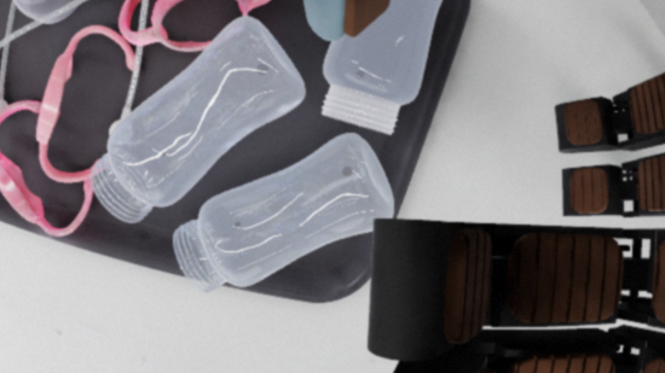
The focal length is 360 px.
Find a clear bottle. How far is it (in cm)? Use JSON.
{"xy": [284, 202], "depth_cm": 21.4}
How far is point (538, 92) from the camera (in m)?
0.31
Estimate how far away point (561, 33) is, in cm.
29.7
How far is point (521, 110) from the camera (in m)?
0.31
